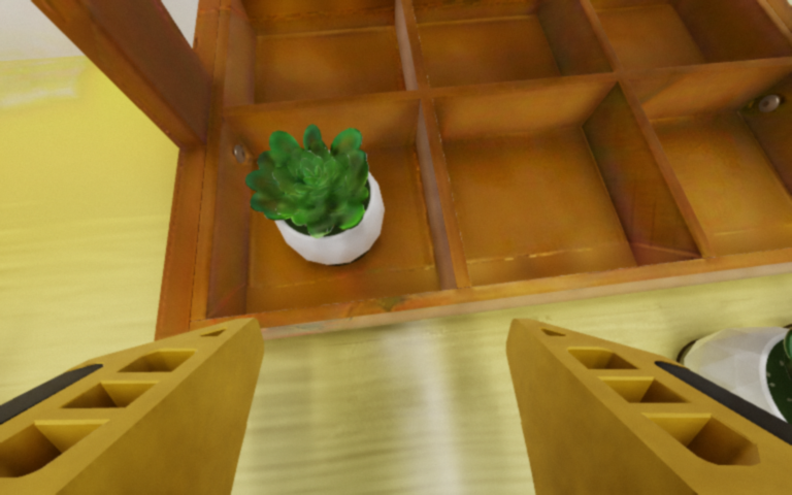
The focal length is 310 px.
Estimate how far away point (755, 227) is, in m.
0.206
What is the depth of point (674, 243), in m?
0.169
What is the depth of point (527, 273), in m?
0.193
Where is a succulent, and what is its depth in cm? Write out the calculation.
Location: (320, 215)
Edges: (257, 211), (376, 181)
Size in the image = sqrt((376 - 257)^2 + (211 - 181)^2) = 123 px
Real size ≈ 5.9 cm
Depth = focal length * real size / size in the image = 310 * 5.9 / 123 = 14.9 cm
